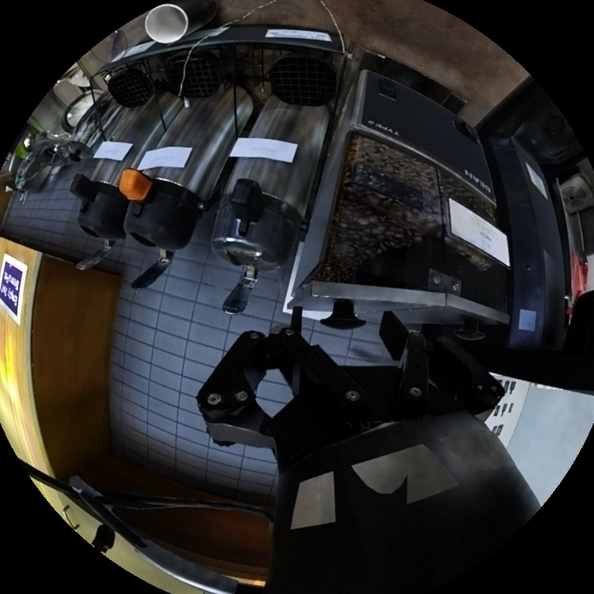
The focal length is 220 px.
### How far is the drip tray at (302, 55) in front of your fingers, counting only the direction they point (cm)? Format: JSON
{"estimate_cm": 13.1}

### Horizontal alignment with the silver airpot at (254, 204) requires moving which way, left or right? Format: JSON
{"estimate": "left"}

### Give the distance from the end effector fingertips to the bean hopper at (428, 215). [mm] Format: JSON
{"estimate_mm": 117}

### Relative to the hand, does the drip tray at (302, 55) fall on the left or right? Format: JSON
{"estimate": "left"}

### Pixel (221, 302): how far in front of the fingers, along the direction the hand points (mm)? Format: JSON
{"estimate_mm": 311}

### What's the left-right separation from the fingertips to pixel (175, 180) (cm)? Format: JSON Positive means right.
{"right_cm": -23.2}

